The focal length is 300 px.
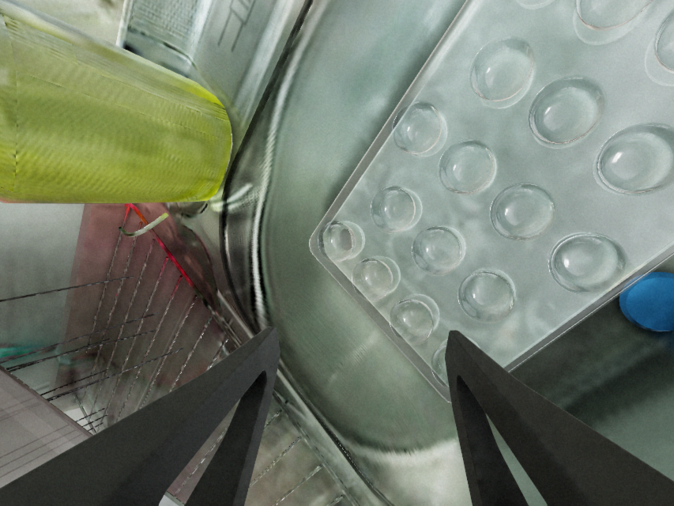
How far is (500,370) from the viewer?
0.242ft

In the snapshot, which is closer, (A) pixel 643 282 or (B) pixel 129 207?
(A) pixel 643 282

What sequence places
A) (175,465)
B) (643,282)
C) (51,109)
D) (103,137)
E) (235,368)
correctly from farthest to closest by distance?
1. (643,282)
2. (103,137)
3. (51,109)
4. (235,368)
5. (175,465)

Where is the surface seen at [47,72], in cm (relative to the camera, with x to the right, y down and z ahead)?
(-13.5, -8.5, 15.5)

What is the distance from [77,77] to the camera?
0.164m

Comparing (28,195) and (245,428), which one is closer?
(245,428)

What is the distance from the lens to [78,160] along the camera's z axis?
180mm

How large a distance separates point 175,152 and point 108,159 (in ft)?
0.119

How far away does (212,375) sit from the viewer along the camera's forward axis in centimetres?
7.6

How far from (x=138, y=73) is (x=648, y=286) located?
14.55 inches

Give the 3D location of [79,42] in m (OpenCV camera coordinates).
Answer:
(-0.134, -0.111, 0.172)

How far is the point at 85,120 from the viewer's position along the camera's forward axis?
171 millimetres

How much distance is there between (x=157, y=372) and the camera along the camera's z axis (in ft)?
1.118

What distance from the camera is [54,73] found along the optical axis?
157 millimetres

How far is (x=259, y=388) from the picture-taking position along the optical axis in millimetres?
99

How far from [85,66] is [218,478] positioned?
0.660 ft

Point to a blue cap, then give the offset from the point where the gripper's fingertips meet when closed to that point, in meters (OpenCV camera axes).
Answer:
(645, 307), offset (0.221, 0.008, 0.093)
